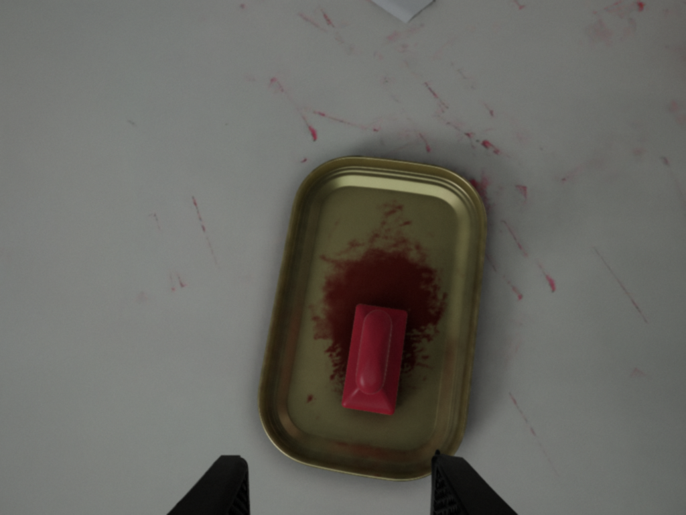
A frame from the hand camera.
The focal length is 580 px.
[request] Would you say the red stamp at (364, 387) or pixel (660, 379) is farther from the camera?
[reply] Pixel (660, 379)
[request] Would you say pixel (291, 288) or pixel (51, 63) is farther from the camera?
[reply] Pixel (51, 63)
[request] How much distance lies between pixel (653, 214) and the red stamp at (364, 387), point to point?
[reply] 158 mm
[request] What distance separates pixel (617, 86) from the camera?
[reply] 273 mm
[request] Could you tell me how far apart pixel (660, 379) and pixel (291, 288) really are?
[reply] 160 mm
[request] I want to know how far pixel (237, 177) is from the camera.
[reply] 274 mm
[request] I'd like to know the distance between pixel (51, 63) and pixel (237, 352).
[reply] 180 mm
